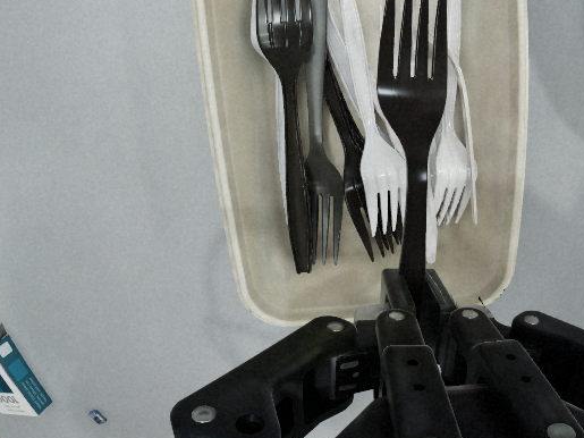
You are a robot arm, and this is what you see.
Between the white plastic fork at pixel x=390, y=175 and the black plastic fork at pixel x=416, y=128, the greater distance from the camera belongs to the white plastic fork.
The distance between the lens and the surface at x=388, y=145 is 221 millimetres.
Along the depth axis, the surface at x=295, y=76 lies beyond the surface at x=424, y=257 by 59 millimetres.
In the comparison between the surface at x=331, y=203 and the surface at x=286, y=353, the closer to the camera is the surface at x=286, y=353.
From the viewpoint of this photo, the surface at x=267, y=9 is 192 millimetres away.
Relative to the camera, the surface at x=381, y=18 sits at a depth of 206 millimetres.
